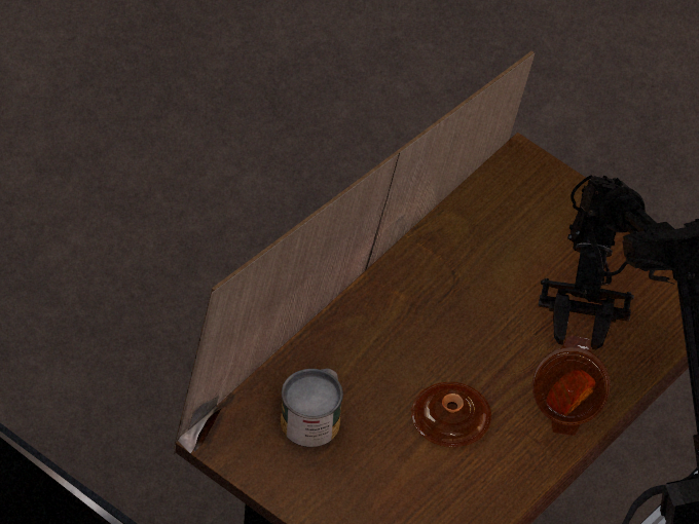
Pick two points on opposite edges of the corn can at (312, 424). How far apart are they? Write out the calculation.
Physical size ~ 6.4 cm
Edge pixels: (280, 421), (339, 427)
Size in the image = sqrt((339 - 280)**2 + (427 - 421)**2) = 59 px
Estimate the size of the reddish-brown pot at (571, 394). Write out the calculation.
Physical size ~ 8.6 cm
Edge pixels: (541, 411), (600, 359)
Size in the image = sqrt((600 - 541)**2 + (411 - 359)**2) = 79 px
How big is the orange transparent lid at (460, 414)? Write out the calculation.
Physical size ~ 8.8 cm
Edge pixels: (411, 414), (491, 414)
Size in the image = 491 - 411 = 80 px
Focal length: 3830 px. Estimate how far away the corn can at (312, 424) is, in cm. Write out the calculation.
Depth = focal length * physical size / size in the image = 3830 * 6.4 / 59 = 415.5 cm
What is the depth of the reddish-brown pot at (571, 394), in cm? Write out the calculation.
Depth = focal length * physical size / size in the image = 3830 * 8.6 / 79 = 416.9 cm
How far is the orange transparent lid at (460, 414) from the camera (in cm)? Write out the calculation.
Depth = focal length * physical size / size in the image = 3830 * 8.8 / 80 = 421.3 cm
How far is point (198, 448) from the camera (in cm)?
417.5
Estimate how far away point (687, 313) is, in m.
3.927
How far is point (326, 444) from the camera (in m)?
4.180
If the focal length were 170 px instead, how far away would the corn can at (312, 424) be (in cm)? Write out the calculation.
Depth = focal length * physical size / size in the image = 170 * 6.4 / 59 = 18.4 cm
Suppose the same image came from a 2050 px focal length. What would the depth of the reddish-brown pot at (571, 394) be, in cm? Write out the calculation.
Depth = focal length * physical size / size in the image = 2050 * 8.6 / 79 = 223.2 cm
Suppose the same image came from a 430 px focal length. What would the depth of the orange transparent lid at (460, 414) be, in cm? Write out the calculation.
Depth = focal length * physical size / size in the image = 430 * 8.8 / 80 = 47.3 cm
